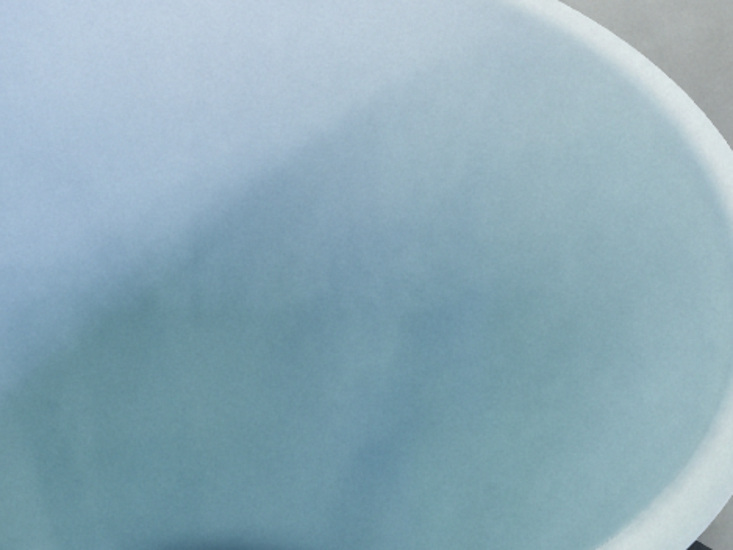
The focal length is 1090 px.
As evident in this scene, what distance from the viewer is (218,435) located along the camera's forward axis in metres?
0.160

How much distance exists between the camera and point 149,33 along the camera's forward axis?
119mm

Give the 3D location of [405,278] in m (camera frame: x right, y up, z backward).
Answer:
(0.005, -0.001, -0.136)

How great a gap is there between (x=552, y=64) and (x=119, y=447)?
0.083m

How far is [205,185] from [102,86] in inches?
0.75

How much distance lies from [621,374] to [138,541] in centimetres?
9.2

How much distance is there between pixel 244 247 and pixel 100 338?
0.023 m

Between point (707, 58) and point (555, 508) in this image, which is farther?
point (707, 58)

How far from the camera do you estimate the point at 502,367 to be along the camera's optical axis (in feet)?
0.422

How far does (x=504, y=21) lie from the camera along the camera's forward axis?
0.112m

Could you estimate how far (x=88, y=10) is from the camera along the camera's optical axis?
114 mm

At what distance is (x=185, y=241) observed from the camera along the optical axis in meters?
0.137

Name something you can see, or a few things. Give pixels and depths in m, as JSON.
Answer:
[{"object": "blue cup", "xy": [121, 349], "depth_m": 0.144}]

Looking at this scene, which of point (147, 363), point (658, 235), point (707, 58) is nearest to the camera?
point (658, 235)

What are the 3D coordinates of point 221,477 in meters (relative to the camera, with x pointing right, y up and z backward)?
(-0.022, -0.031, -0.166)

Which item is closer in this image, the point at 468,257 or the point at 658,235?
the point at 658,235

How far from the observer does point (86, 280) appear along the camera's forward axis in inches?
5.26

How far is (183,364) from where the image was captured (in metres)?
0.150
